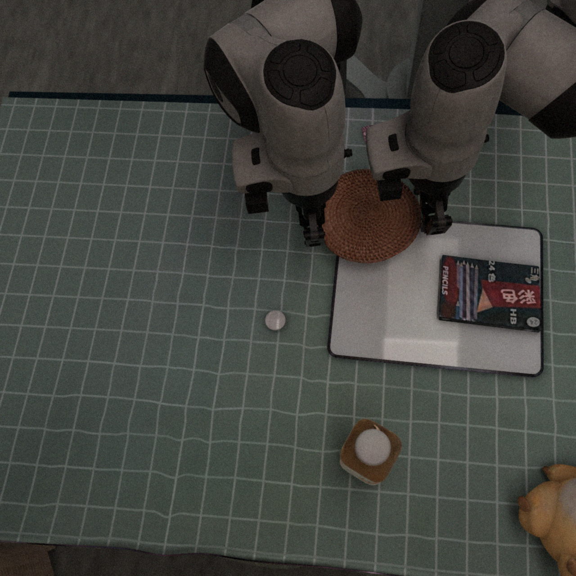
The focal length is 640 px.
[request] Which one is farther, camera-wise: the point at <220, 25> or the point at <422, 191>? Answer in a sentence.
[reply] It's the point at <220, 25>.
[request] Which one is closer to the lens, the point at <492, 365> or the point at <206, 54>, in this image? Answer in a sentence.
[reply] It's the point at <206, 54>.
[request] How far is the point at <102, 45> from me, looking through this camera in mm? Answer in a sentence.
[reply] That's 2002 millimetres.
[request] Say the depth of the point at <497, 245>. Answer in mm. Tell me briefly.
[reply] About 942 millimetres from the camera.
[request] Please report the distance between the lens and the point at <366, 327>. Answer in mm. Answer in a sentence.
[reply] It's about 917 millimetres away.
